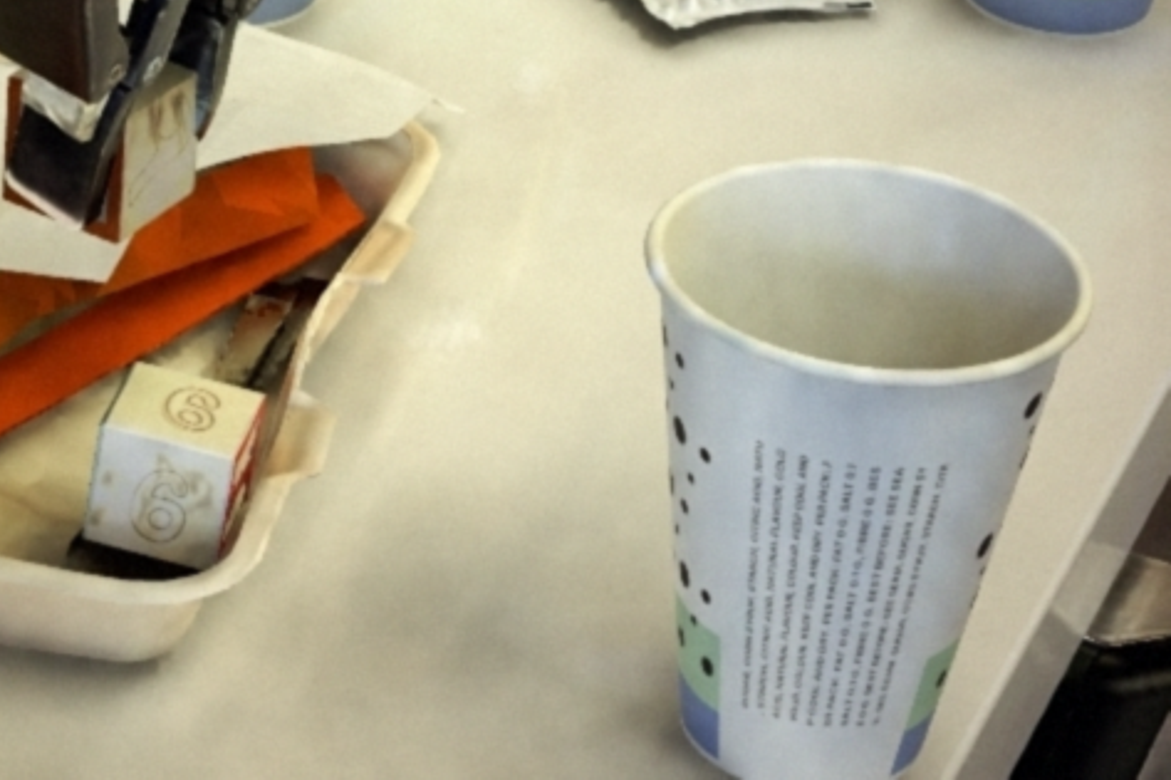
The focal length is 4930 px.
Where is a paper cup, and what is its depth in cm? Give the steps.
Position in the image: (850, 313)
Opposite edges: (860, 158), (908, 769)
Apparent span = sqrt((908 - 860)^2 + (769 - 158)^2) = 613 px
Physical span ≈ 12.8 cm
Depth = focal length * physical span / apparent span = 4930 * 12.8 / 613 = 102.9 cm
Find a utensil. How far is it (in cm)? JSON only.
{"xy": [261, 310], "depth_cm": 117.3}
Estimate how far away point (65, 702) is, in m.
1.043
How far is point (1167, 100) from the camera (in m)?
1.317
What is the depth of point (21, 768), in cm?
102.1
